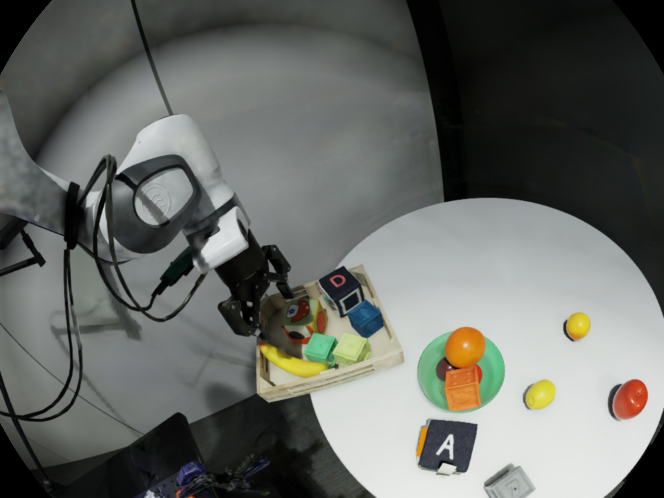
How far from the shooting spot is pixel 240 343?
1.05 meters

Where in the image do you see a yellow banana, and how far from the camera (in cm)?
(283, 358), 51.4 cm

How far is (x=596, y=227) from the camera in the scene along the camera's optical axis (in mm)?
617

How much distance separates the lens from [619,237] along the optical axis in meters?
0.52

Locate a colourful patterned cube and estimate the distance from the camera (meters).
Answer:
[305,318], 0.540 meters

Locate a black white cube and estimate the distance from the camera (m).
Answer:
(436, 455), 0.259 m

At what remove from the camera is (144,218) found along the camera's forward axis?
18.6 cm

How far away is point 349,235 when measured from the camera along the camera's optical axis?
41.67 inches

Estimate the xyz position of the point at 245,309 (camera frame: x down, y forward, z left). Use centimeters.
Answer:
(9.0, 36.3, 12.9)

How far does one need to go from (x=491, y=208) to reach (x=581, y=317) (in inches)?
21.33

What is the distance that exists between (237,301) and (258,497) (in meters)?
1.19

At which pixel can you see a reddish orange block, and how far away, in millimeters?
(462, 381), 339 millimeters

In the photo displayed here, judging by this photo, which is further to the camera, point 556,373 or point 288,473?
point 288,473

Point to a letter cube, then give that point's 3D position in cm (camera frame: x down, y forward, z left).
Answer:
(339,297), at (10.8, 57.1, -1.7)

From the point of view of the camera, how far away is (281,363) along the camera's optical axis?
1.665 ft

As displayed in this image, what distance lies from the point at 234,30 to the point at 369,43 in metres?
0.48

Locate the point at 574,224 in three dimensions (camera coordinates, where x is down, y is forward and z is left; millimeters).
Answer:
(-82, 593, -812)

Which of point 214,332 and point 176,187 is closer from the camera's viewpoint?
point 176,187

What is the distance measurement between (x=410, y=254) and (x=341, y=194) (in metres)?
0.37

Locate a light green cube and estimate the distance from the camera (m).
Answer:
(348, 354), 0.474 m

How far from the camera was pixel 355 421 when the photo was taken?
40.6 cm

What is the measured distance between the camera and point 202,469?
0.968 ft

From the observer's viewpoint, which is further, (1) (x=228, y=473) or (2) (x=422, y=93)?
(2) (x=422, y=93)
